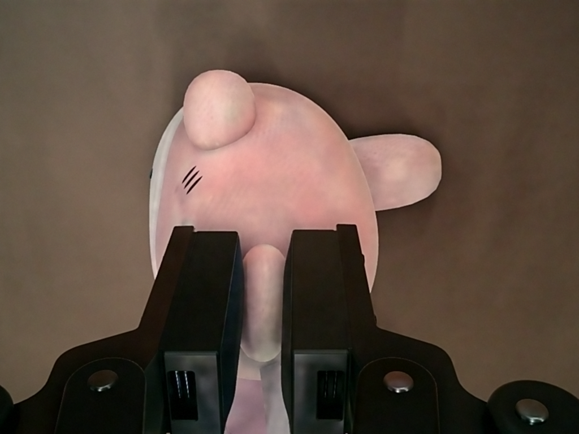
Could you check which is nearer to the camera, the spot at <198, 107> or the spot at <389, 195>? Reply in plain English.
Of the spot at <198, 107> and the spot at <389, 195>, the lower depth value goes to the spot at <198, 107>.
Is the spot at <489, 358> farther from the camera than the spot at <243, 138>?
Yes
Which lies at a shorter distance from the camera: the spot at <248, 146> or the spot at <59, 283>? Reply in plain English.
Looking at the spot at <248, 146> and the spot at <59, 283>, the camera sits closer to the spot at <248, 146>.
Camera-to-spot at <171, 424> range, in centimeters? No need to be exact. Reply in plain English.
Relative to the camera, the spot at <171, 424> sits at a depth of 12 cm.
